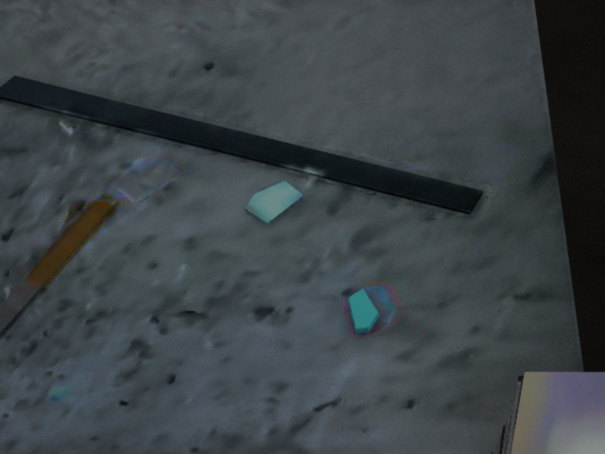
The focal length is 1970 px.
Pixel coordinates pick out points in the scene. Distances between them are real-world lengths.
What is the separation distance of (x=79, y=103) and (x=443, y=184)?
0.454m

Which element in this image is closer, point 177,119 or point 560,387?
point 560,387

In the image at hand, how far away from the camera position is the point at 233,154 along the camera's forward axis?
2.310m

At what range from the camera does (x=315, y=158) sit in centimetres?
230.1

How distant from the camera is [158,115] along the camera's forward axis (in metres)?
2.355

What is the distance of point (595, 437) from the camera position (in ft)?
5.887

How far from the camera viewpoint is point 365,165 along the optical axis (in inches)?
90.18

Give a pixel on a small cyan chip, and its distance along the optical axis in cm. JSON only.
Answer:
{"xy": [363, 304], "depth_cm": 214.5}

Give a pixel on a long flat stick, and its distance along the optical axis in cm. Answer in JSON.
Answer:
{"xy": [29, 288], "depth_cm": 218.2}

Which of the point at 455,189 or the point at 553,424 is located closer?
the point at 553,424

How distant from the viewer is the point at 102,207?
7.419ft

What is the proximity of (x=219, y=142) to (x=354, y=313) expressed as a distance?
309 millimetres

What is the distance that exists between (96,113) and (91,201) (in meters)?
0.141

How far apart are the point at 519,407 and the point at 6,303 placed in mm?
635

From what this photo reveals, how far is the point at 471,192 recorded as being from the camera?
225.8 cm

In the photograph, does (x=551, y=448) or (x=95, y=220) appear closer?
(x=551, y=448)

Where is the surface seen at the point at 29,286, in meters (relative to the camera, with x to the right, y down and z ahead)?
(-0.302, 0.065, 2.184)

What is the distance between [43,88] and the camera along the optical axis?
239.1 centimetres

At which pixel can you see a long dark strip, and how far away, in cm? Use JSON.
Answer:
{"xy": [113, 116], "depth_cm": 235.6}

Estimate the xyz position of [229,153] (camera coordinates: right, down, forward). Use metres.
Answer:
(-0.086, -0.086, 2.312)
